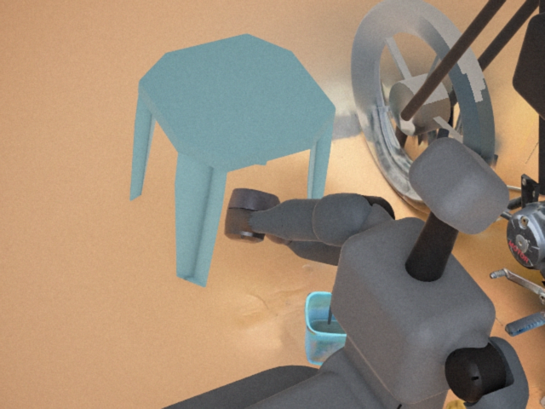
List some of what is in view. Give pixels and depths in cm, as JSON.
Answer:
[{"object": "motorcycle footpeg", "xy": [518, 326], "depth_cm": 335.1}, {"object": "light blue plastic stool", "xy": [233, 84], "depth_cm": 364.9}, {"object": "silver gear shift lever", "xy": [501, 273], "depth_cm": 347.2}]

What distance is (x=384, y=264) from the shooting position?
2761mm

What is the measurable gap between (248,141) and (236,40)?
38.2cm

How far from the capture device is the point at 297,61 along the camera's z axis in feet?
12.27

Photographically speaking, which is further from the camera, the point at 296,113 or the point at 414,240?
the point at 296,113

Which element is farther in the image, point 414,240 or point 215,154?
point 215,154

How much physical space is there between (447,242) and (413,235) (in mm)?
145

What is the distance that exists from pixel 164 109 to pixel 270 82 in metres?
0.29

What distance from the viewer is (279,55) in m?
3.75

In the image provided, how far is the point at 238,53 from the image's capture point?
373.9cm

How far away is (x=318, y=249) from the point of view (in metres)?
3.26

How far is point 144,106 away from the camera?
12.150ft

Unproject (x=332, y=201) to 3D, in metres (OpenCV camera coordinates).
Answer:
(0.119, -0.006, 2.919)

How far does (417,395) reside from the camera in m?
2.77

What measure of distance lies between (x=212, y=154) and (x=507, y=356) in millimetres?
1061

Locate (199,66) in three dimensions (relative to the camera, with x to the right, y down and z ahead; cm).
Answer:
(-18.2, -34.5, 368.5)

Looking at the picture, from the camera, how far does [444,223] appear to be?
2.66 meters

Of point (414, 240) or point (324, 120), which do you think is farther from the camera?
point (324, 120)
